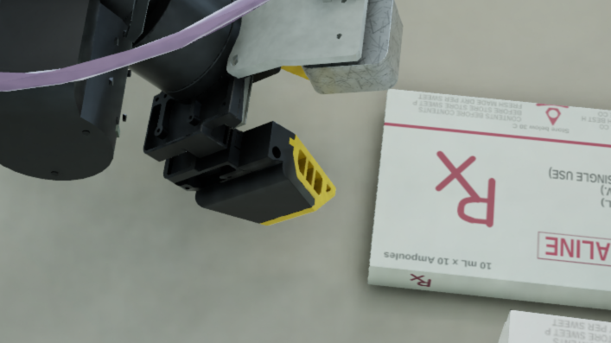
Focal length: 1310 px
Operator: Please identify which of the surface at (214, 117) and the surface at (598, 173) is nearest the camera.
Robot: the surface at (214, 117)
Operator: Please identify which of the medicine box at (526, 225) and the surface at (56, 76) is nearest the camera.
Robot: the surface at (56, 76)
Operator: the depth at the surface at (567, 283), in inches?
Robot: about 26.8 inches
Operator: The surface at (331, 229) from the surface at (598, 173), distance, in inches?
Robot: about 5.9 inches
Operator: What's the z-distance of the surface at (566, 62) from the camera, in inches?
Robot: about 30.7 inches
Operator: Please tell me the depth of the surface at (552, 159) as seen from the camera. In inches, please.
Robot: about 28.3 inches
